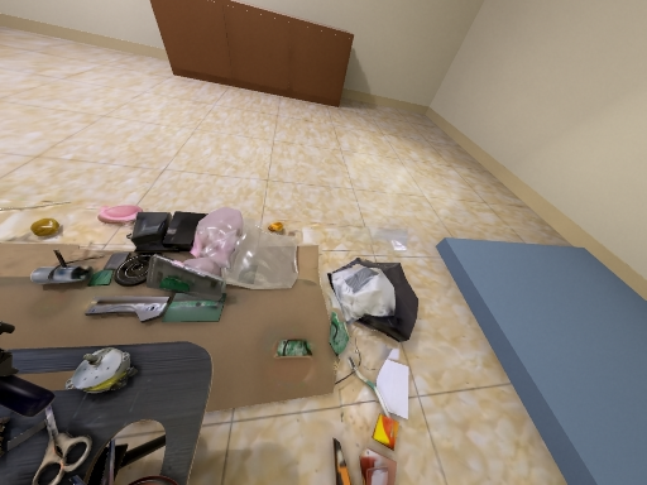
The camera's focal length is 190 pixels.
- Give me the range from the camera to the clear plastic bag at (250, 265).
- 65.5 cm.
- How far away from the viewer does the spot at (191, 392) sit?
- 27.2 cm.
- How far apart, point to point, are the spot at (49, 323) and the black bag at (397, 325)?
- 94.3 cm.
- Tell me how far into the scene the grey plastic casing at (159, 274) sits, measured from the camera.
- 57.4 cm.
- Range to the black bag at (397, 325)?
- 61.4 cm.
- How far back is the spot at (85, 214) relative to the spot at (600, 394), as seen by the camera?
- 14.2 cm.
- Can you see whether the spot at (49, 323) or the spot at (609, 384) is farther from the camera?
- The spot at (609, 384).
- depth of the spot at (111, 197)
- 77.4 cm.
